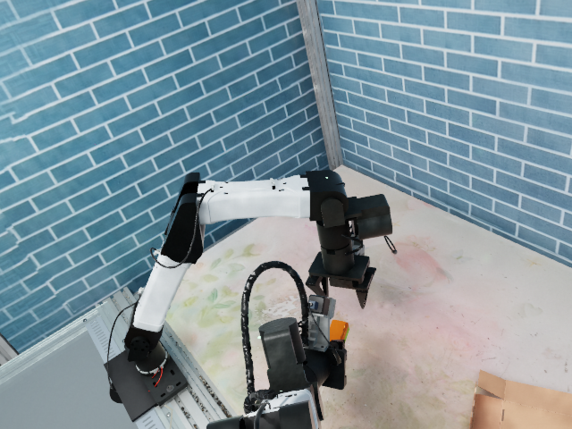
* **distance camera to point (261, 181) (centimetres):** 79.0
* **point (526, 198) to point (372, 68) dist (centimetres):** 47.8
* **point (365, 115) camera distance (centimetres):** 130.5
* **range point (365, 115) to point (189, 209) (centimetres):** 72.0
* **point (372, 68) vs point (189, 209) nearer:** point (189, 209)
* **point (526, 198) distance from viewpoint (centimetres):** 100.0
